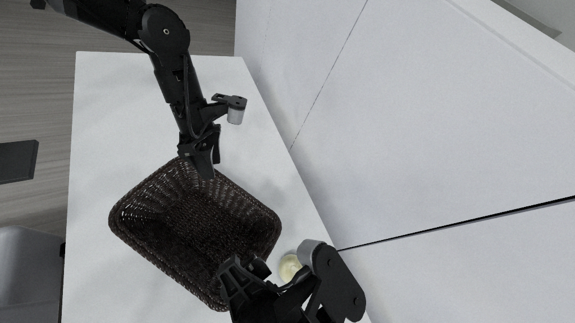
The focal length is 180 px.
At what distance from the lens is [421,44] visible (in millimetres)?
301

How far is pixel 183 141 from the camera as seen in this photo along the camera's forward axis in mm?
293

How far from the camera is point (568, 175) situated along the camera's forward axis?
20.6cm

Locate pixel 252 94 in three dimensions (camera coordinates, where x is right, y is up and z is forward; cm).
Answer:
(-14.1, 27.4, 75.4)

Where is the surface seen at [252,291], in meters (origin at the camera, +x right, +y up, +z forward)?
(-0.035, -0.131, 0.186)

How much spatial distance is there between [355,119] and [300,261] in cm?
37.3

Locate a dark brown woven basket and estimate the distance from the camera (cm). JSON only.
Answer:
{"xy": [192, 269], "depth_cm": 35.7}

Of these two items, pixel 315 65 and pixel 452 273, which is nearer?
pixel 452 273

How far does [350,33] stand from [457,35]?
215 millimetres

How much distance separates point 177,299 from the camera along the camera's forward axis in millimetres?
381

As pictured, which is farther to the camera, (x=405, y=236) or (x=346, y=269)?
(x=405, y=236)

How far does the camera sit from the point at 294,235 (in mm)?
513

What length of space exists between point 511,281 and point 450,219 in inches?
3.92

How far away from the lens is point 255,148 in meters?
0.625

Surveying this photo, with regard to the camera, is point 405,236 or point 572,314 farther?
point 405,236

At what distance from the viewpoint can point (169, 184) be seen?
42.9 centimetres

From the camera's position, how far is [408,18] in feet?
1.016

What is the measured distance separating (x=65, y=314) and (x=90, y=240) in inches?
4.83
